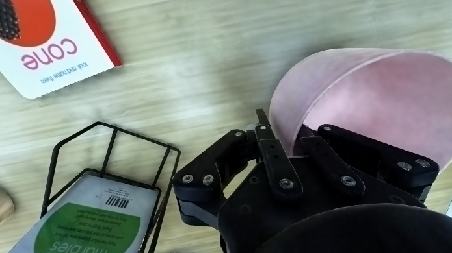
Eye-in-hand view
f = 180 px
* **pixel (451,36) in-plane TCP correction:** right 19 cm and up 7 cm
* **pixel (451,36) forward distance from tips along the gripper's pointing direction:** 4 cm
